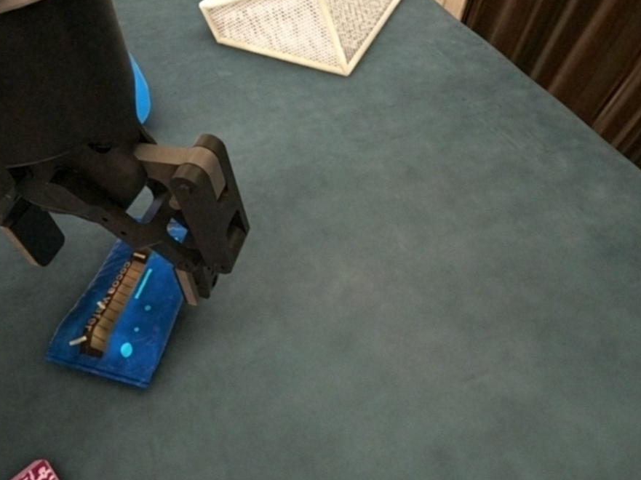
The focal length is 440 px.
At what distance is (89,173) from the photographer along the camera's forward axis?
16.6cm

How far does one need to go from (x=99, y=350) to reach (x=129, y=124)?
143 mm

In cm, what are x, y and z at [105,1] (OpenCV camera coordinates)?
(-6.6, -7.3, 13.4)

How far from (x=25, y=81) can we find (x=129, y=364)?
0.544 feet

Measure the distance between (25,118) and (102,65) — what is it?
28mm

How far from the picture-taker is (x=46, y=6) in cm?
11.3

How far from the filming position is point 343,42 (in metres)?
0.459

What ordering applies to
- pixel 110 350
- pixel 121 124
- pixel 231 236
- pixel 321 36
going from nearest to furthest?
1. pixel 121 124
2. pixel 231 236
3. pixel 110 350
4. pixel 321 36

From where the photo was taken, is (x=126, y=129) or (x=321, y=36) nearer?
(x=126, y=129)

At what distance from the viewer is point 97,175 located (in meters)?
0.166

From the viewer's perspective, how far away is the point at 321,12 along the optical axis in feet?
1.279

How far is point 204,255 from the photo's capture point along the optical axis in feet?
0.626

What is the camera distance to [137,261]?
10.69 inches

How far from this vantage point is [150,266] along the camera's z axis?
0.270 meters

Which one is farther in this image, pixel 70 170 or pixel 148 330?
pixel 148 330

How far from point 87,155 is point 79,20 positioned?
0.049 metres

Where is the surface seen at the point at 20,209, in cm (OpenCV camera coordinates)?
(-15.2, -1.6, 22.2)

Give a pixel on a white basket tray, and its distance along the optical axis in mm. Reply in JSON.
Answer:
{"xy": [256, 12], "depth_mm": 416}
